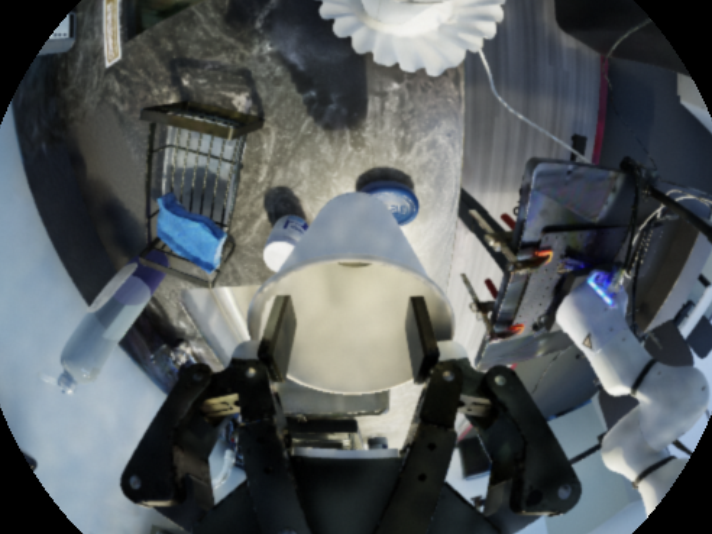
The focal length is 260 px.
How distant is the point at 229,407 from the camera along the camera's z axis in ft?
0.27

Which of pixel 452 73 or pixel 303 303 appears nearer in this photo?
pixel 303 303

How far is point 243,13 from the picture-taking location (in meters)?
0.17

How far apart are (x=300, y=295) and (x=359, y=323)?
41 millimetres

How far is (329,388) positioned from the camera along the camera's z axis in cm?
13.0

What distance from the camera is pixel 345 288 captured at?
18.9 centimetres

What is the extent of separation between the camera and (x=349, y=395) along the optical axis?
0.76m

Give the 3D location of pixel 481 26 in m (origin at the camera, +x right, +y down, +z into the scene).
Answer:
(0.118, -0.227, 0.156)

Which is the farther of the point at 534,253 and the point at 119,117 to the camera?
the point at 534,253

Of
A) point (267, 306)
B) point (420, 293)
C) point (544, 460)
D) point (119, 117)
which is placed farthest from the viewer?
point (119, 117)

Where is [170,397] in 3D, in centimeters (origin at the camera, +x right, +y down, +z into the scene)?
(-6.4, 4.5, 6.7)

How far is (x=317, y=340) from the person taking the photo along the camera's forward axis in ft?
0.49

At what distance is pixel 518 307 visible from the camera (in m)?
0.51

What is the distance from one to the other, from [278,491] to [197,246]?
28.7 cm

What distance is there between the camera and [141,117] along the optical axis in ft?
0.52

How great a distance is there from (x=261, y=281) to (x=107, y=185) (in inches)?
12.26
